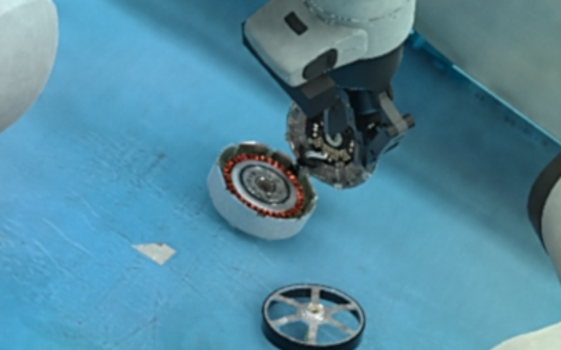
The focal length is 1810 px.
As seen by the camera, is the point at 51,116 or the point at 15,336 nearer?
the point at 15,336

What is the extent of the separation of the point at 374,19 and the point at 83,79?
393 millimetres

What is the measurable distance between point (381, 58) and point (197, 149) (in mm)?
296

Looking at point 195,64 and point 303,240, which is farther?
point 195,64

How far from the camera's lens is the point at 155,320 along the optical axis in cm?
146.3

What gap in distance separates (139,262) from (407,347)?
0.811 feet

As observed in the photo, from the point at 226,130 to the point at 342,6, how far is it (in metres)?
0.367

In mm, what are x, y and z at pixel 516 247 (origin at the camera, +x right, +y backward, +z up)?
(227, -1737, -70)

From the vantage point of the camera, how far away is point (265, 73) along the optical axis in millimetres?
1771

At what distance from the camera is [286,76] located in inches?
53.31

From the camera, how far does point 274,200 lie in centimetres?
158.7

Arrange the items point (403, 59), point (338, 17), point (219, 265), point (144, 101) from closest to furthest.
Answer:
point (338, 17)
point (219, 265)
point (144, 101)
point (403, 59)

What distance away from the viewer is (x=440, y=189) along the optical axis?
1.754 metres

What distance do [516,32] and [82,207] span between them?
1.869 ft

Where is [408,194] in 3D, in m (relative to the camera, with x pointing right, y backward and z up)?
(0.122, -1.726, -0.019)

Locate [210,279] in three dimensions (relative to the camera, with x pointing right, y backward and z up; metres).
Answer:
(-0.059, -1.526, -0.088)

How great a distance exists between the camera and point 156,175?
159.3cm

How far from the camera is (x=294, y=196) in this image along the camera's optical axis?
5.260ft

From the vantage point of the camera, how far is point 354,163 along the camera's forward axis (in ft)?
5.021

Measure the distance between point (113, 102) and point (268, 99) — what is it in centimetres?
17.1

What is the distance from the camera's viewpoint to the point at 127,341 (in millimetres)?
1434

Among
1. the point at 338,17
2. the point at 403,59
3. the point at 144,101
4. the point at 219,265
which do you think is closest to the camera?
the point at 338,17
